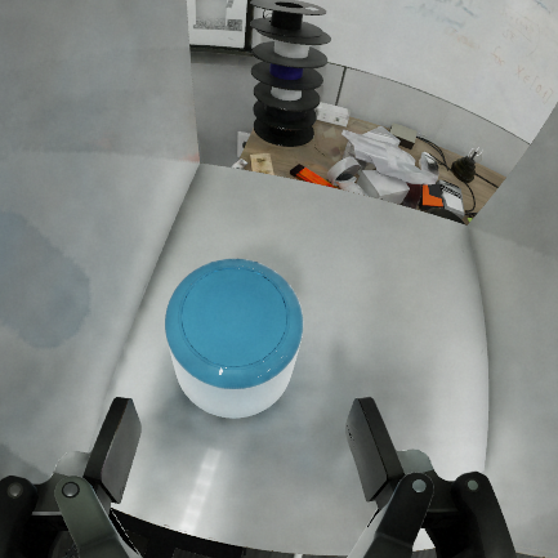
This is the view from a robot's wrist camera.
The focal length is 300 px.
Which is nearer to the fingers' tips: the spot at pixel (258, 227) or the spot at pixel (187, 196)? Use a full sentence. Among the spot at pixel (258, 227) and the spot at pixel (187, 196), the end effector's fingertips are closer to the spot at pixel (258, 227).
Going 0.12 metres along the direction the fingers point: short of the spot at pixel (445, 365) still? Yes or no? No.
Give the lateral move that would center the gripper on the spot at pixel (445, 365). In m, please. Use a full sentence. Relative to the jaws, the side-to-side position of the spot at pixel (445, 365) is 0.154 metres to the right.
